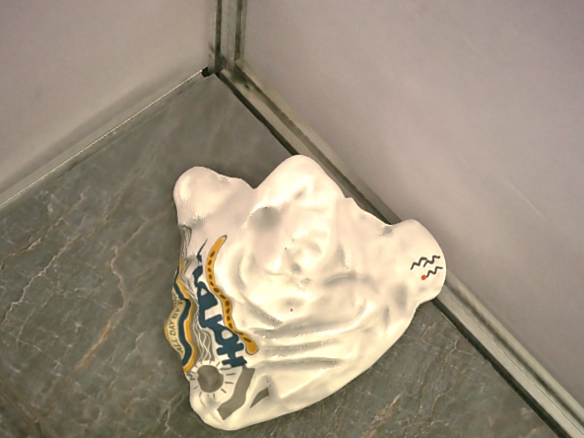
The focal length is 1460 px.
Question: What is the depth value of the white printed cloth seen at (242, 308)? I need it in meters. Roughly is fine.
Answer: 1.2 metres

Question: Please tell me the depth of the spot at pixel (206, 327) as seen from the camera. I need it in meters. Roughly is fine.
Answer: 1.2 metres

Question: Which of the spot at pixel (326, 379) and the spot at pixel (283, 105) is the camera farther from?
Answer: the spot at pixel (283, 105)

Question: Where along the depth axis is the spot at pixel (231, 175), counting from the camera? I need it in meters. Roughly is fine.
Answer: 1.4 metres

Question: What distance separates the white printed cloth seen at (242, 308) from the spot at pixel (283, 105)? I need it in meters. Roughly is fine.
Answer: 0.3 metres

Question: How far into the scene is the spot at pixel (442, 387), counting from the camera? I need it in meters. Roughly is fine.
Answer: 1.3 metres

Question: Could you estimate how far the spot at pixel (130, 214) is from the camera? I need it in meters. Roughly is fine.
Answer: 1.4 metres

